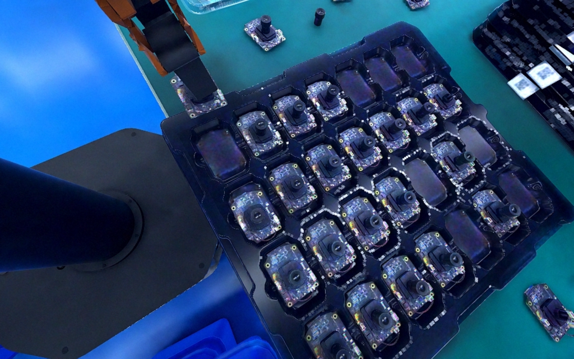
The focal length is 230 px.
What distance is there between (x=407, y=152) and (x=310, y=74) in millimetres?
161

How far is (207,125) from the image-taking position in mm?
264

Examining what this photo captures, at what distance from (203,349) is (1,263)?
430 mm

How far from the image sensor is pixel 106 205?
1.534 ft

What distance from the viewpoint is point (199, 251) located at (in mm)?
569

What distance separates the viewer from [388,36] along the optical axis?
13.22 inches

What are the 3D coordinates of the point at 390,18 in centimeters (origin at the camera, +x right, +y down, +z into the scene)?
(17.1, -26.5, 37.4)

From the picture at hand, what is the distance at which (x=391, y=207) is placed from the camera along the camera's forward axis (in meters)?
0.271

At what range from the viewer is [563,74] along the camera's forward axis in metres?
0.317

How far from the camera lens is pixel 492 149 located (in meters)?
0.317

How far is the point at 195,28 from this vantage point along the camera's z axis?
0.319 meters

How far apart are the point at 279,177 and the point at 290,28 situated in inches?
9.30

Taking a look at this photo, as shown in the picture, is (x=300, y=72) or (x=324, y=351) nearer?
(x=324, y=351)

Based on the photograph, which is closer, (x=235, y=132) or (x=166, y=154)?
(x=235, y=132)

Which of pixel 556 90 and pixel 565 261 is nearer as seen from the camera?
pixel 565 261

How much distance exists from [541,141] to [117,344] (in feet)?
4.188

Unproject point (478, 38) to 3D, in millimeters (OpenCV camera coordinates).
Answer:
(315, -231, 373)

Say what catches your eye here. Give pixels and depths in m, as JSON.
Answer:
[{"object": "circuit board", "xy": [403, 281], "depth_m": 0.242}]
